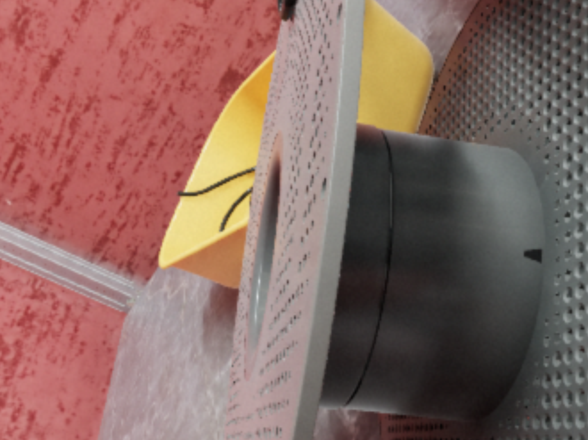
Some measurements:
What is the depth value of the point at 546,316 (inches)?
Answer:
6.4
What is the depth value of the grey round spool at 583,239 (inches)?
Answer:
6.0
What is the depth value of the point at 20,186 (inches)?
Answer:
34.5
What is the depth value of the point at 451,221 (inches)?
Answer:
6.5
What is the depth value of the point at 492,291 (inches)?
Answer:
6.5
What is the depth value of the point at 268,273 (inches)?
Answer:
8.8
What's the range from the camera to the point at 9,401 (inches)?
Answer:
28.2
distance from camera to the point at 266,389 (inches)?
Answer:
5.6
